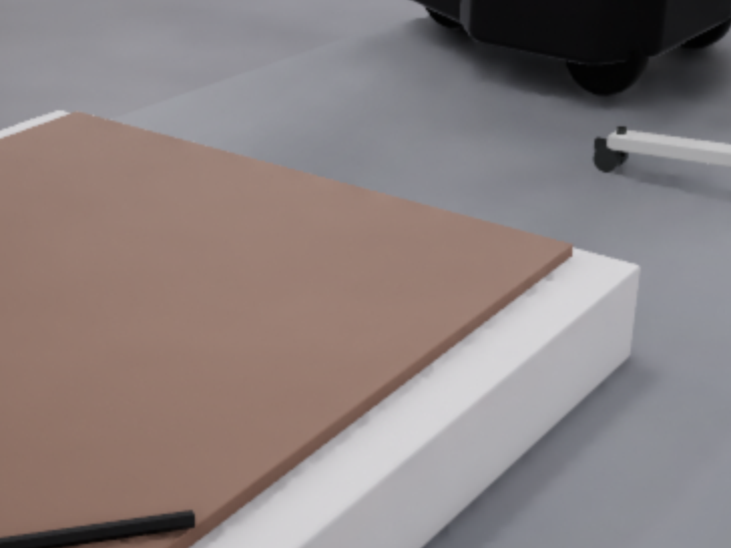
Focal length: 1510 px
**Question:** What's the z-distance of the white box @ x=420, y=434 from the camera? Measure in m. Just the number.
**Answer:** 1.4

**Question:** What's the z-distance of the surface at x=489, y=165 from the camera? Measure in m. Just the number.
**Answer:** 2.4

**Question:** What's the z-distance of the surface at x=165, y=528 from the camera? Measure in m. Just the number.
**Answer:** 1.2

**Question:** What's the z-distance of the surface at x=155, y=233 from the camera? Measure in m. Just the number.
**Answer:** 1.7

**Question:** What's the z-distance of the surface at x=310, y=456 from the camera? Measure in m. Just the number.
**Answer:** 1.3

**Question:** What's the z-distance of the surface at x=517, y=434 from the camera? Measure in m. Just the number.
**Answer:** 1.6

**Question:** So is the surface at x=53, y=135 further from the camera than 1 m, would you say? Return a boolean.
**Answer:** true

